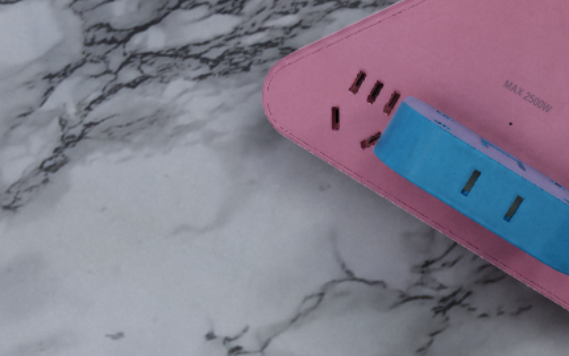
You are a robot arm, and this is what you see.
Prompt: Which lies at the greater depth: the blue plug at column 502, row 186 or pixel column 24, row 3?
Response: Pixel column 24, row 3, by depth.

Prompt: Along the viewing direction, how far away is pixel column 524, row 29?
Response: 0.275 m or so.

Prompt: In this picture, how far from the camera is pixel column 311, row 322?
Response: 0.327 m.

Prompt: Need depth of pixel column 530, row 330 from the camera.
Response: 0.320 m from the camera.

Prompt: Tell me the distance from the viewpoint to pixel column 303, row 98.
Response: Approximately 0.300 m.

Prompt: Ranking pixel column 557, row 46 and pixel column 63, row 185 by distance from the camera, which comes out farther?
Response: Pixel column 63, row 185 sits farther back.

